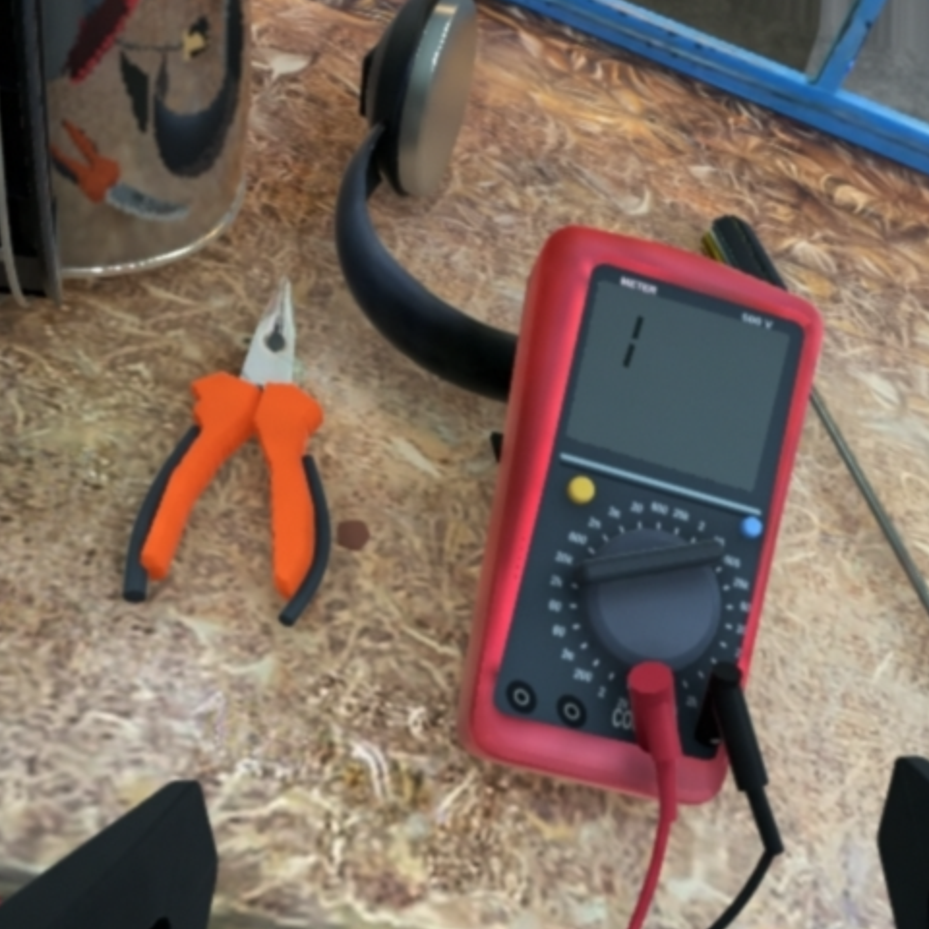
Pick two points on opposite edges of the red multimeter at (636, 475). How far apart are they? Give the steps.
Physical span ≈ 16.9 cm
Edges: (569, 781), (686, 249)
Span in pixels = √((686 − 569)² + (781 − 249)²) = 545 px
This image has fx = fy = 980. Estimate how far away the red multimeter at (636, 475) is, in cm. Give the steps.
Depth = focal length × physical span / span in pixels = 980 × 16.9 / 545 = 30.4 cm
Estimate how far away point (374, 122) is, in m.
0.43
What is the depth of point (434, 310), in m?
0.38
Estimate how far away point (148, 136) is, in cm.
32.9
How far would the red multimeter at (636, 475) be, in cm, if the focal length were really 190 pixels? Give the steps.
Depth = focal length × physical span / span in pixels = 190 × 16.9 / 545 = 5.9 cm
